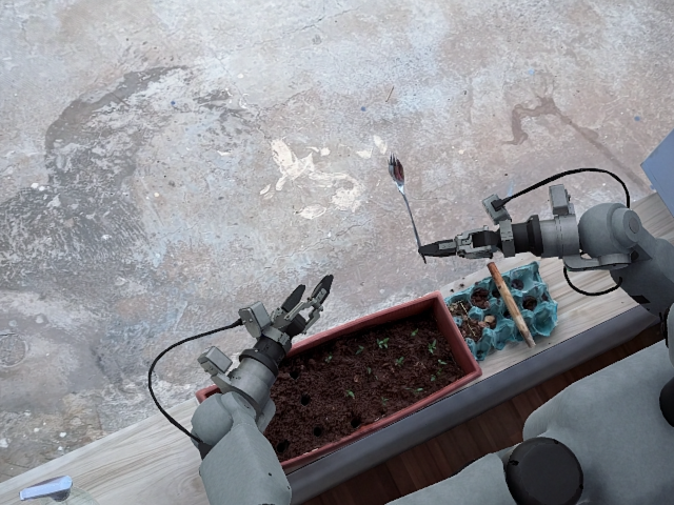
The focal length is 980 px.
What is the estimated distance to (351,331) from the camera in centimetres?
183.1

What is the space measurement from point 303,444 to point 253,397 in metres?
0.28

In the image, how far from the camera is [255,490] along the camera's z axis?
1.28m

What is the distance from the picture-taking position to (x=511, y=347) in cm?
200.4

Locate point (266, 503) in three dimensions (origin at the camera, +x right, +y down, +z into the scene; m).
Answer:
(-0.091, 0.327, 1.271)

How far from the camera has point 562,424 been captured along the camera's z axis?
50.17 inches

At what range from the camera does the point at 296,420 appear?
1.75 m

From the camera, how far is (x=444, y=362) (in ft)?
5.91

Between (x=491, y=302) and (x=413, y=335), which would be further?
(x=491, y=302)

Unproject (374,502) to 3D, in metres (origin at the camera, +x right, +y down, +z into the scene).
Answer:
(0.090, 0.601, 2.349)

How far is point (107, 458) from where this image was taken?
1813 millimetres

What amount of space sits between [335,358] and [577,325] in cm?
55.7

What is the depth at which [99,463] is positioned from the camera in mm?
1807

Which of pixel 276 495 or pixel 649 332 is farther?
pixel 649 332

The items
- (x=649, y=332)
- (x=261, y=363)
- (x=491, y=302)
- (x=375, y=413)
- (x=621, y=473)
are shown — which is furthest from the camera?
(x=649, y=332)

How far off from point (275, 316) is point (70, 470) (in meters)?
0.52

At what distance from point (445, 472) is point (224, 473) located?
3.818 feet
